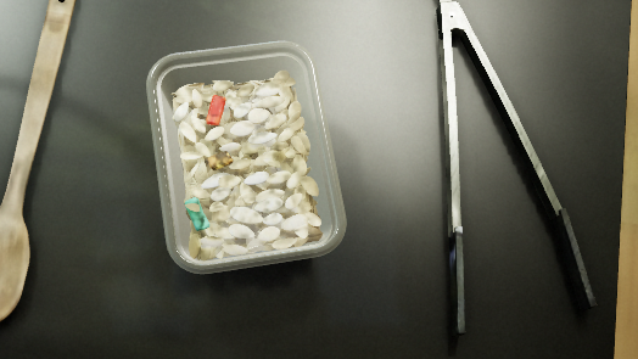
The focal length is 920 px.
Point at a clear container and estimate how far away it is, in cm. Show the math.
Pixel: (262, 65)
Opposite edges: (229, 46), (261, 265)
Size in the image = √((261 − 229)² + (265 − 46)²) = 221 px
True size ≈ 18.0 cm
Distance from the camera = focal length × true size ÷ size in the image = 920 × 18.0 ÷ 221 = 74.9 cm
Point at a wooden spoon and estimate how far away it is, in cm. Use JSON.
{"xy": [10, 256], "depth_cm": 73.4}
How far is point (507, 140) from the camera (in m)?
0.813
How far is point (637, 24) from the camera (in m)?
1.664
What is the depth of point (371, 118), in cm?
80.7
